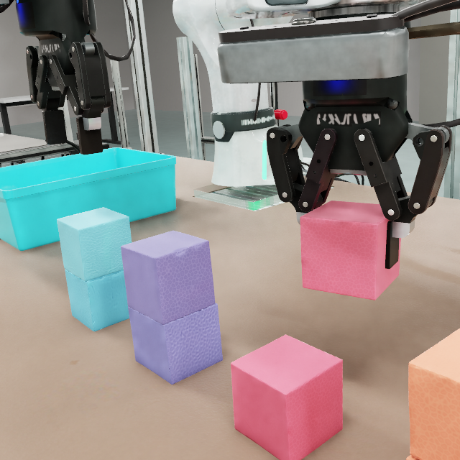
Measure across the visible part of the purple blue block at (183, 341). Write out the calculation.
True size ≈ 8.5 cm
Opposite edges: (133, 346), (220, 338)
Size in pixels = √((220 − 133)² + (346 − 338)²) = 87 px
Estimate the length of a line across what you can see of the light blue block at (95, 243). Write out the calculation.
True size ≈ 8.2 cm
Opposite edges: (61, 249), (131, 238)
Size in pixels = √((131 − 61)² + (249 − 238)²) = 71 px
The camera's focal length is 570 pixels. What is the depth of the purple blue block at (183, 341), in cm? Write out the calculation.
Depth = focal length × true size ÷ size in pixels = 570 × 8.5 ÷ 87 = 55.7 cm
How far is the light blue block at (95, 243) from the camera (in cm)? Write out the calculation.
Depth = focal length × true size ÷ size in pixels = 570 × 8.2 ÷ 71 = 65.8 cm
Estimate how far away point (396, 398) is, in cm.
46.3
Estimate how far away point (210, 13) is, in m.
1.035
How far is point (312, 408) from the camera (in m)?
0.399
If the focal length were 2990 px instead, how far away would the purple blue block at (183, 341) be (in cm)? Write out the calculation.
Depth = focal length × true size ÷ size in pixels = 2990 × 8.5 ÷ 87 = 292.1 cm
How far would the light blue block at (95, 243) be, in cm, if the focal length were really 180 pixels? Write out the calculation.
Depth = focal length × true size ÷ size in pixels = 180 × 8.2 ÷ 71 = 20.8 cm
